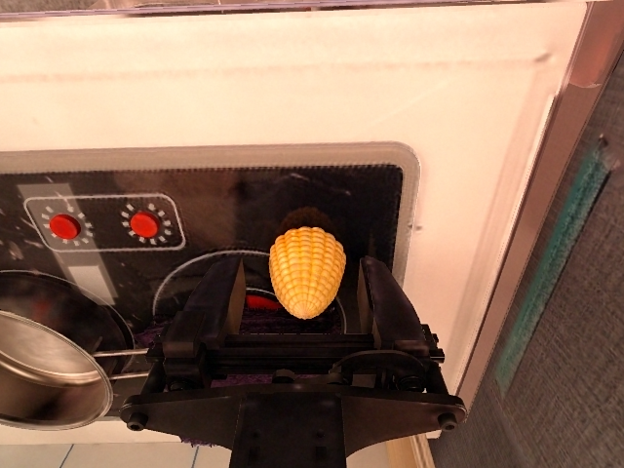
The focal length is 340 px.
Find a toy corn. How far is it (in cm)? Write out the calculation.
Location: (303, 251)
Endpoints: (270, 273), (342, 273)
Size in pixels = 342 − 270 = 72 px
Real size ≈ 3.2 cm
Depth = focal length × real size / size in pixels = 340 × 3.2 / 72 = 15.1 cm
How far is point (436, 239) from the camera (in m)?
0.167
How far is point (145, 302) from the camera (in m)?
0.184
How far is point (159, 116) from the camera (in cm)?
13.6
